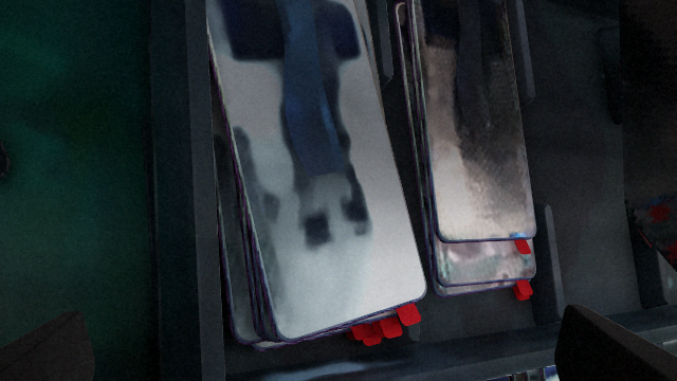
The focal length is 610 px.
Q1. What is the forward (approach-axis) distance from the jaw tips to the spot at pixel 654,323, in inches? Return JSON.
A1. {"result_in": 7.6}

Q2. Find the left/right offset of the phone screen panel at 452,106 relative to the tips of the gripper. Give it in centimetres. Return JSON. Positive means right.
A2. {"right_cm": 6.8}

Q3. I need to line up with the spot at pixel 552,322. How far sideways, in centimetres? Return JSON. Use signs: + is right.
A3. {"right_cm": 12.6}

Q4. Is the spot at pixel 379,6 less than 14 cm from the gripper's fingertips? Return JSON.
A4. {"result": false}

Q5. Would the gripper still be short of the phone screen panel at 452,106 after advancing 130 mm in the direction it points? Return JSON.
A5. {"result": true}

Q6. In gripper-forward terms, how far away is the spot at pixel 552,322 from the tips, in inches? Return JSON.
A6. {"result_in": 6.8}

